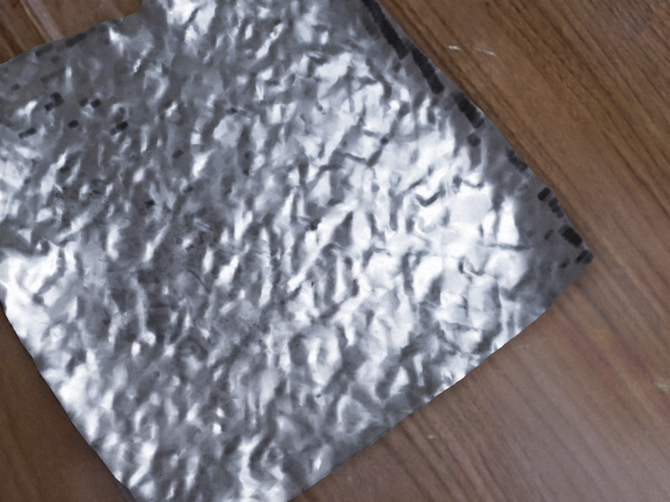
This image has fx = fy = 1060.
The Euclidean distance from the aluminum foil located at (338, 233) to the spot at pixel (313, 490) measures 0.123 m.
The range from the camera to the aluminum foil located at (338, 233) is 0.515 m.
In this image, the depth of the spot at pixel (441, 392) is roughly 0.496 m.
